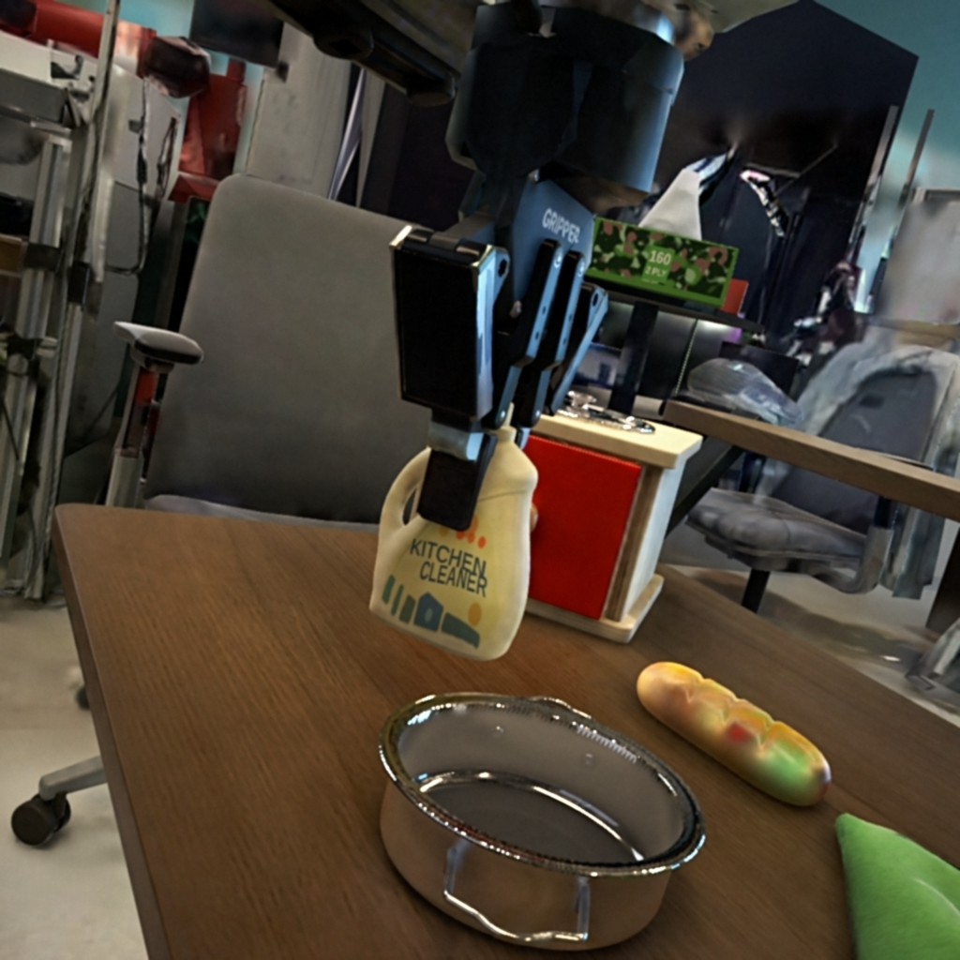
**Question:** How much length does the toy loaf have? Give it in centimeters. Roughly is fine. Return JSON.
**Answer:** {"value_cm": 9}

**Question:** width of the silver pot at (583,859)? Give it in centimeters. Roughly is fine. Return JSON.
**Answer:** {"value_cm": 9}

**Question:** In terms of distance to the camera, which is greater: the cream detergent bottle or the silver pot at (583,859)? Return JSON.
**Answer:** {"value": "cream detergent bottle"}

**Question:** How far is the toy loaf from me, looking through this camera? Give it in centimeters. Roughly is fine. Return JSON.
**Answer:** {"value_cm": 37}

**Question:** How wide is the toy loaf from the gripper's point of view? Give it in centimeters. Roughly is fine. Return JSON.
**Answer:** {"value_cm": 3}

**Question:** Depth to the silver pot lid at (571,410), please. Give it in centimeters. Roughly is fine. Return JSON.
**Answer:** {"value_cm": 56}

